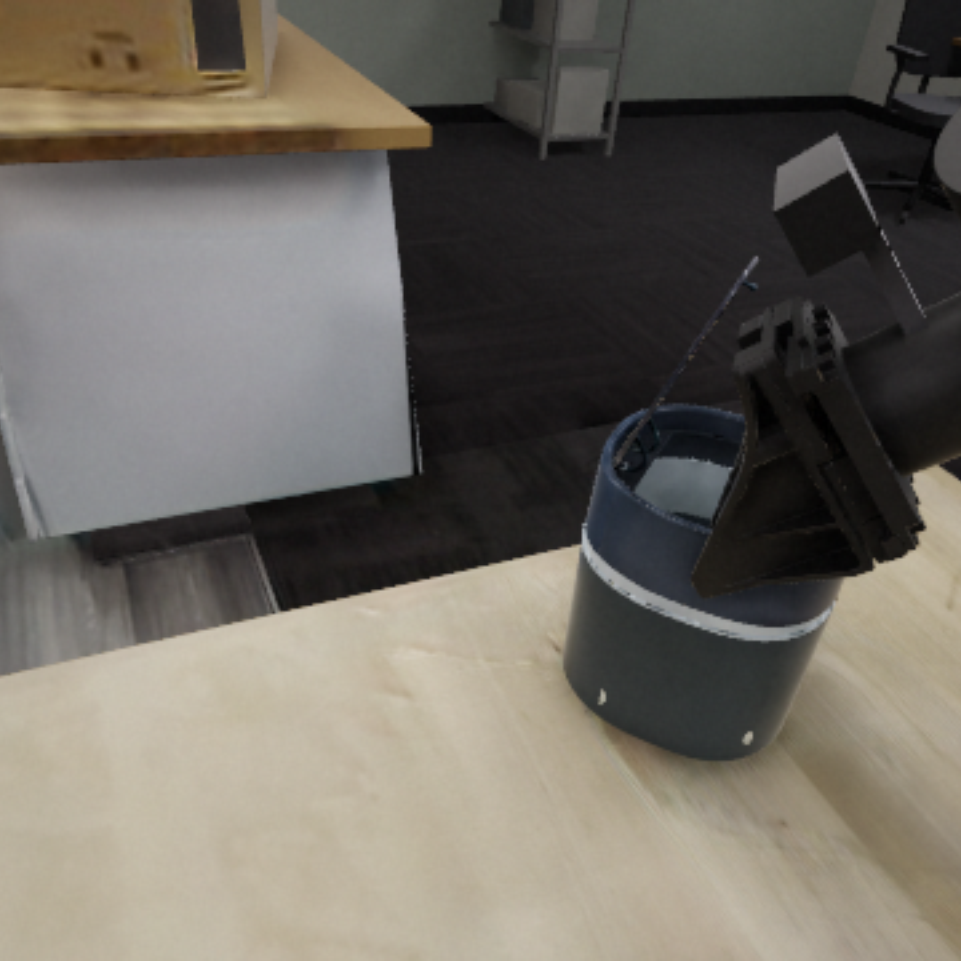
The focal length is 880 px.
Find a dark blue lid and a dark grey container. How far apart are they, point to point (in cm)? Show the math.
Dark blue lid: at (617, 508), depth ≈ 42.2 cm
Dark grey container: at (703, 684), depth ≈ 43.8 cm
Gap across the image ≈ 9.9 cm
Depth gap = 43.8 − 42.2 = 1.6 cm
Straight-line distance = √(gap across the image² + depth gap²) = √(9.9² + 1.6²) = 10.0 cm
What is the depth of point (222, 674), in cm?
49.7
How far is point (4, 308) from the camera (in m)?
1.544
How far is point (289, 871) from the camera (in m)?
0.405
